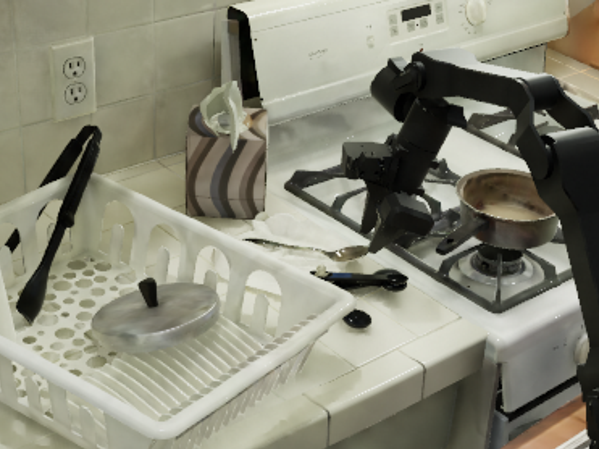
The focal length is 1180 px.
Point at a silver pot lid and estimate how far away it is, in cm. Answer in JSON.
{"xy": [115, 328], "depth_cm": 136.2}
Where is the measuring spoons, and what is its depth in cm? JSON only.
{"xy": [343, 281], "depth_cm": 156.7}
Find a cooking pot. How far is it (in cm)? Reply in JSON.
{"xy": [506, 209], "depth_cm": 178.0}
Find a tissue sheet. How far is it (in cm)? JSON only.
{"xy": [231, 94], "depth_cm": 164.4}
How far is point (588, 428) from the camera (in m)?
1.263
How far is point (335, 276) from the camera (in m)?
1.566
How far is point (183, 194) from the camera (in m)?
1.754
